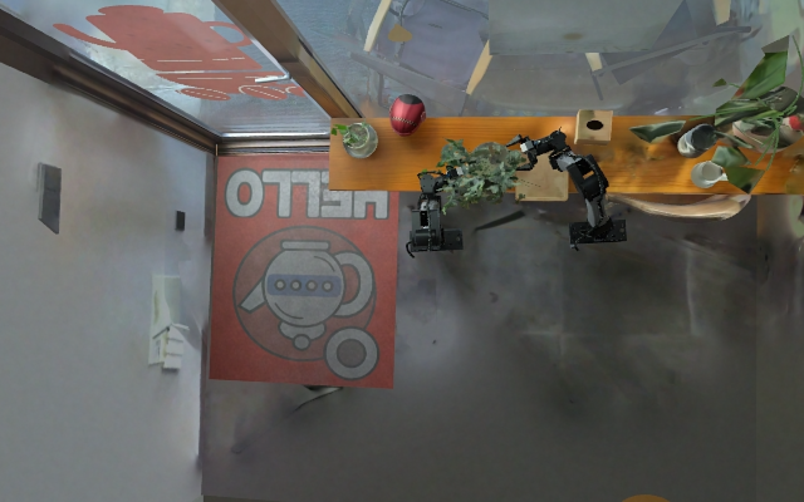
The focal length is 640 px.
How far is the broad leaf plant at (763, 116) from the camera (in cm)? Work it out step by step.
Physical span ~ 29.4 cm
Edges: (734, 84), (789, 145)
Span in pixels = sqrt((789 - 734)**2 + (145 - 84)**2) = 82 px
Distance from the camera = focal length * physical span / span in pixels = 640 * 29.4 / 82 = 229.5 cm
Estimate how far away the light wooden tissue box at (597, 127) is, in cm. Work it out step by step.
Physical span ~ 13.1 cm
Edges: (575, 126), (611, 128)
Span in pixels = sqrt((611 - 575)**2 + (128 - 126)**2) = 36 px
Distance from the camera = focal length * physical span / span in pixels = 640 * 13.1 / 36 = 232.9 cm
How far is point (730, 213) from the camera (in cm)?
228.7
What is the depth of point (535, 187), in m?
2.505
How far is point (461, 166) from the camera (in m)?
2.352
